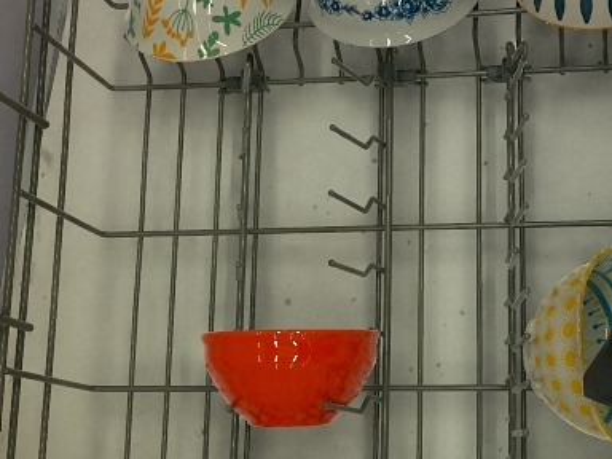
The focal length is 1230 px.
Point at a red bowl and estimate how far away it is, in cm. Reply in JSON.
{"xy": [281, 362], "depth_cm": 71.9}
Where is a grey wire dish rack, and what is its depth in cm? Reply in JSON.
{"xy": [384, 80], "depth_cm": 84.3}
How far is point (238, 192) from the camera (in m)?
0.894
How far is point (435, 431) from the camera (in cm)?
83.5
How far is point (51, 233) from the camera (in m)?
0.909
